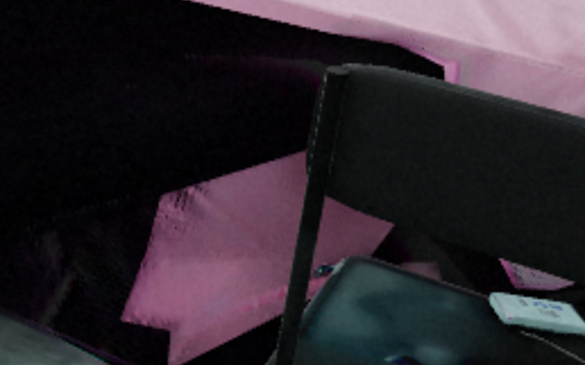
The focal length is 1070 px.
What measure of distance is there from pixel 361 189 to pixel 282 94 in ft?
1.62

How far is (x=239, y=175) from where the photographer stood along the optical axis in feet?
5.31

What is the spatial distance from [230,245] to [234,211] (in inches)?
2.43

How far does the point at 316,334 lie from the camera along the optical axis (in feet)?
4.45

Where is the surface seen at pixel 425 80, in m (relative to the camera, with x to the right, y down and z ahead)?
(0.127, -0.099, 1.049)

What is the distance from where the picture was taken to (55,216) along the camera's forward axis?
183.9cm

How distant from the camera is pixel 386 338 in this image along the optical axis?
1.37 meters

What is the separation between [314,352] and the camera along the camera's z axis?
1322mm

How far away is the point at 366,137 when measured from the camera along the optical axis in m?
1.08

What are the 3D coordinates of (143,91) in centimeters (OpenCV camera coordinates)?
(-23.4, -14.3, 166.9)

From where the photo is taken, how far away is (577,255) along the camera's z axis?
3.459 ft

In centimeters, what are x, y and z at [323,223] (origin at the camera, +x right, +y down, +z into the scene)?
(4.3, 5.9, 159.3)

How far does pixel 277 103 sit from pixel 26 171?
0.51m

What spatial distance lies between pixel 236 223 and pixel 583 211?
714mm

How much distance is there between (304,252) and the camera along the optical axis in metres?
1.15

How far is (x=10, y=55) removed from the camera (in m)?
1.74
